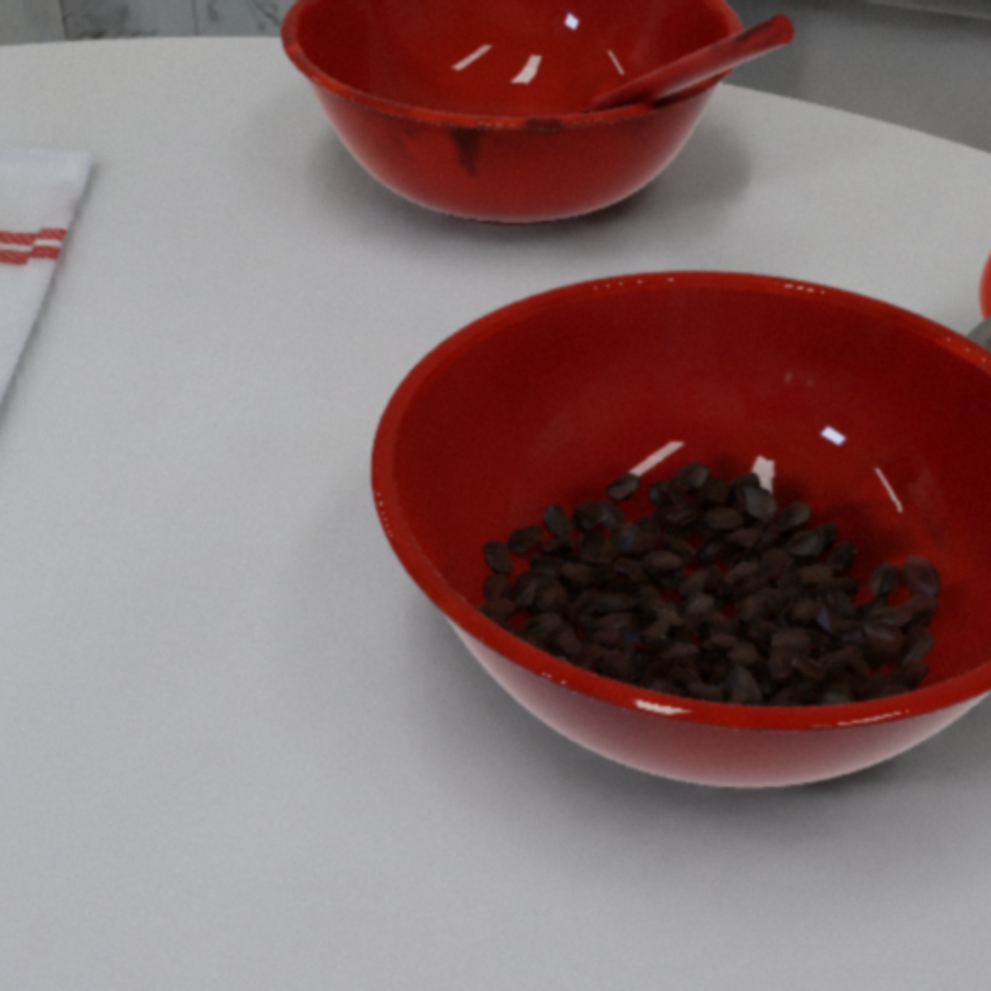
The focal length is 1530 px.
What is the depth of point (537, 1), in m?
0.600
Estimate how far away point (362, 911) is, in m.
0.311
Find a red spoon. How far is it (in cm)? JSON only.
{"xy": [647, 91], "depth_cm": 47.9}
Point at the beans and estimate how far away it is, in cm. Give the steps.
Pixel: (756, 678)
Edges: (508, 540), (928, 630)
Size in pixels = sqrt((928 - 508)^2 + (630 - 540)^2) = 430 px
True size: about 10.3 cm
Distance from the camera = focal length * true size / size in pixels = 1530 * 10.3 / 430 = 36.6 cm
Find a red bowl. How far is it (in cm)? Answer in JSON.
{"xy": [888, 413], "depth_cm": 39.3}
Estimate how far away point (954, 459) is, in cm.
37.9
